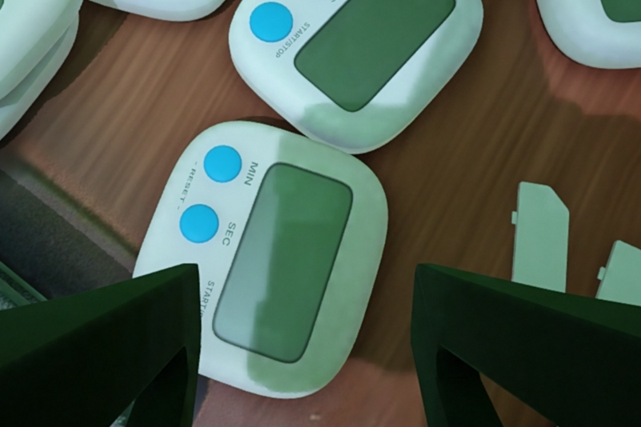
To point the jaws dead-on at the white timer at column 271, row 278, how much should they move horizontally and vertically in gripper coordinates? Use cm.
Left 0.6 centimeters / down 3.0 centimeters

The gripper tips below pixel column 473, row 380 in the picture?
No

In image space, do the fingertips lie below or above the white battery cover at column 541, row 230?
Below

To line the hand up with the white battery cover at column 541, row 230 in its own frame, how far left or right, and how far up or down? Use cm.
Right 7.8 centimeters / down 2.5 centimeters

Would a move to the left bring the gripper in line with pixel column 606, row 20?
No

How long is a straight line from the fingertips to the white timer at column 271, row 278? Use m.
0.071 meters

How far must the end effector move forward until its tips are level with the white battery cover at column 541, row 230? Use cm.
8.6 centimeters

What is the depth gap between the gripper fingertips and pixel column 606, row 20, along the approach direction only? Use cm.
10.3 centimeters

